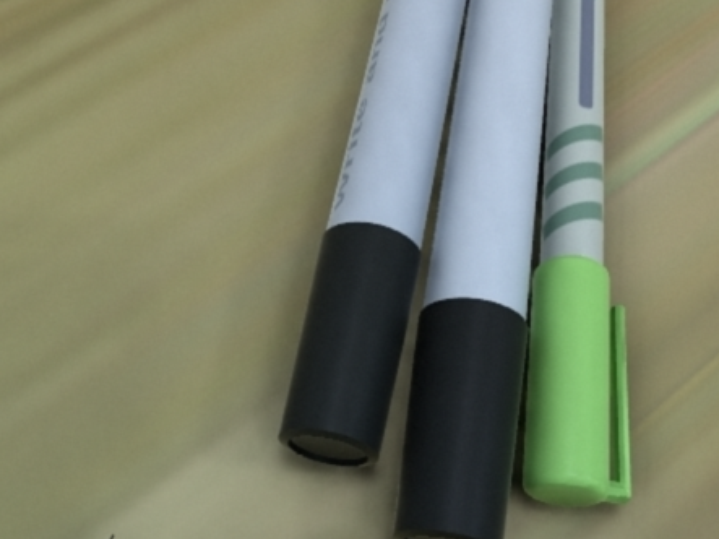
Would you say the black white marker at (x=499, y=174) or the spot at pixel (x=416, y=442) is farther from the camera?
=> the black white marker at (x=499, y=174)
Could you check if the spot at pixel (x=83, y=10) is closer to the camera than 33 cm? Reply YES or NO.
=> YES
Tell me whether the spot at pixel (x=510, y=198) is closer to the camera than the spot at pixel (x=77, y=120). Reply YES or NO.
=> YES
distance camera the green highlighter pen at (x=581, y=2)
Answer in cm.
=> 16.8 cm
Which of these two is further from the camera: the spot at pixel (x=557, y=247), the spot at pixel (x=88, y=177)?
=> the spot at pixel (x=88, y=177)
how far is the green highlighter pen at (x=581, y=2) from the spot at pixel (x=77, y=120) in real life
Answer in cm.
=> 10.5 cm
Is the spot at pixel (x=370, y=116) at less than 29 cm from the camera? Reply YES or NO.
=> YES
